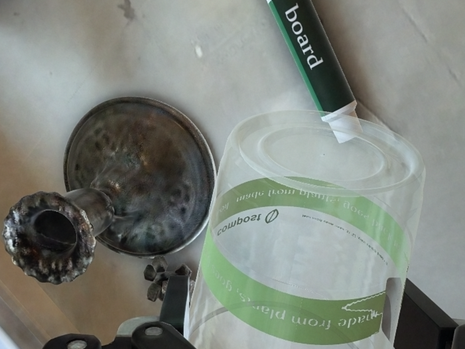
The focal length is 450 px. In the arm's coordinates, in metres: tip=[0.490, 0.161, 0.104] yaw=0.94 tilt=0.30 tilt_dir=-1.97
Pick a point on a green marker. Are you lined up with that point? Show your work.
Green marker: pixel (324, 95)
Going straight down, the gripper lands at: (291, 262)
Offset right in the picture ≈ 0.005 m
Offset up in the picture ≈ 0.069 m
Picture right, in the arm's axes = (cos(yaw), sin(yaw)) = (cos(0.94), sin(0.94)) = (0.590, 0.808)
Picture up, in the arm's axes = (-sin(yaw), cos(yaw)) = (-0.808, 0.590)
Move = offset right × picture right + offset up × picture up = 0.005 × (0.590, 0.808) + 0.069 × (-0.808, 0.590) = (-0.053, 0.045) m
New position = tip + move = (0.490, 0.161) + (-0.053, 0.045) = (0.437, 0.206) m
Distance to move = √((-0.053)² + 0.045²) = 0.070 m
Lined up (within 0.02 m)? 0.070 ≥ 0.02, so no
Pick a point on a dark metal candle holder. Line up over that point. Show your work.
Dark metal candle holder: pixel (129, 148)
Going straight down, the gripper lands at: (291, 262)
Offset right in the picture ≈ -0.095 m
Offset up in the picture ≈ 0.037 m
Picture right, in the arm's axes = (cos(yaw), sin(yaw)) = (cos(0.94), sin(0.94)) = (0.590, 0.808)
Picture up, in the arm's axes = (-sin(yaw), cos(yaw)) = (-0.808, 0.590)
Move = offset right × picture right + offset up × picture up = -0.095 × (0.590, 0.808) + 0.037 × (-0.808, 0.590) = (-0.086, -0.055) m
New position = tip + move = (0.490, 0.161) + (-0.086, -0.055) = (0.404, 0.106) m
Distance to move = √((-0.086)² + (-0.055)²) = 0.102 m
Already lined up (within 0.02 m)? 0.102 ≥ 0.02, so no
